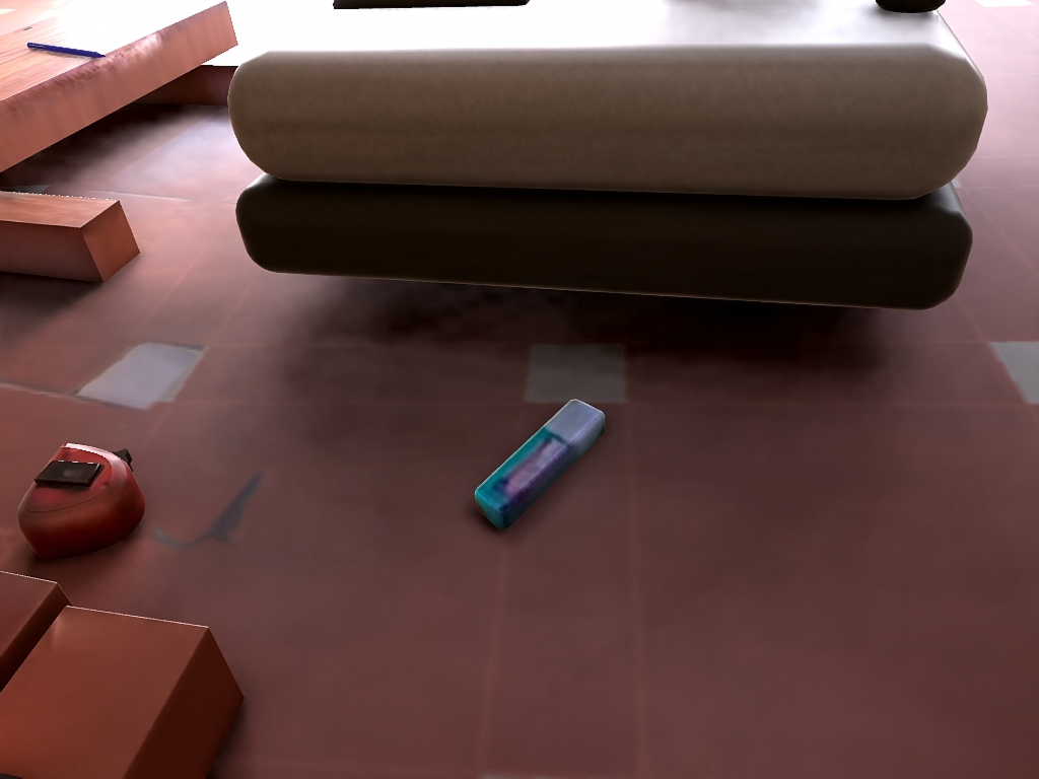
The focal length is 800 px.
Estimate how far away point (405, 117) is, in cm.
49.3
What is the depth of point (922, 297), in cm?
48.1
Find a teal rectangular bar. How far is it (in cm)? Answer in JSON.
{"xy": [522, 467], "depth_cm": 45.5}
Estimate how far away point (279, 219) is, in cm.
55.3
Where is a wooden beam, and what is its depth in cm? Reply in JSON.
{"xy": [67, 238], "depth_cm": 67.3}
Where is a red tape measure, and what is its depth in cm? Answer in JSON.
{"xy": [99, 491], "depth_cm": 43.9}
